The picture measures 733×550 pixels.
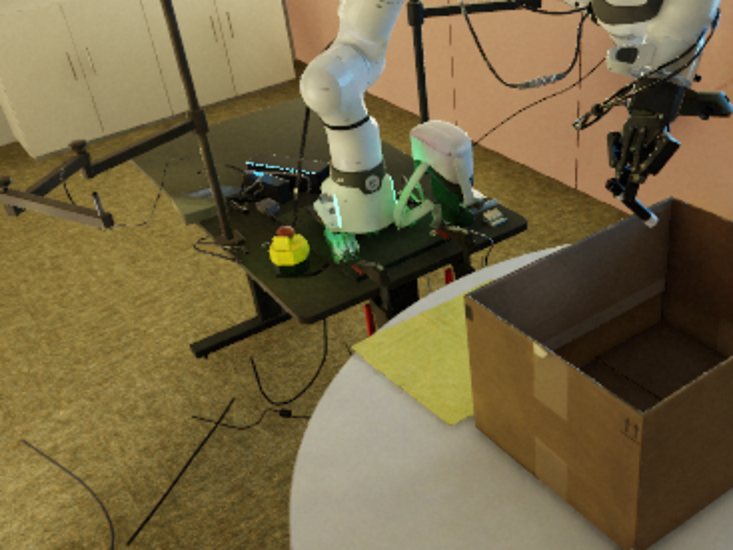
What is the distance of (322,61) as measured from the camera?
1.645 m

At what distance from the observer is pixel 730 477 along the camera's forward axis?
1.140 metres

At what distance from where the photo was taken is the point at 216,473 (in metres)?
2.371

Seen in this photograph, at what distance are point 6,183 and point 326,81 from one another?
60.2cm

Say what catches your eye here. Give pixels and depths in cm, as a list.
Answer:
- brown cardboard box (654,335): 148.6 cm

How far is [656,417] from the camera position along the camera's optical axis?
0.962 m

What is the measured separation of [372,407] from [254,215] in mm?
818

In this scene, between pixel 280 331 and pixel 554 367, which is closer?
pixel 554 367

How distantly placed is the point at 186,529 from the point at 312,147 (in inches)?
44.75

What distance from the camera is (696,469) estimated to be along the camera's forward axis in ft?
3.515

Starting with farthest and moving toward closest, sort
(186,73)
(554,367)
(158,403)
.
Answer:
(158,403), (186,73), (554,367)

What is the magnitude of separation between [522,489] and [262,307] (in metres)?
1.783

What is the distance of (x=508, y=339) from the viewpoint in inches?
45.30

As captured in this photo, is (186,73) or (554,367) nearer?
(554,367)

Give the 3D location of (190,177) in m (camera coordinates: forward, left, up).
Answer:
(2.343, 0.484, 0.263)

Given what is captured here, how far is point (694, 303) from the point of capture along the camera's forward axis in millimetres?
1419

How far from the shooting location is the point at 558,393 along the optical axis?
1.089m

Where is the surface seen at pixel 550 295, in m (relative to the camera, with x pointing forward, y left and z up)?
(1.312, -0.301, -0.034)
